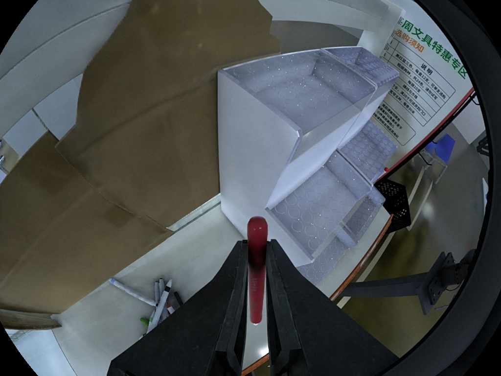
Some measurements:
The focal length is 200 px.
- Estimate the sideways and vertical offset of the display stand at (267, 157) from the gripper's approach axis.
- It's 0.9 cm to the right and 2.1 cm up.
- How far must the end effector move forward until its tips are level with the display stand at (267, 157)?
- 7.4 cm along the approach axis.
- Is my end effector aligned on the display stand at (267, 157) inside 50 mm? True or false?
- true
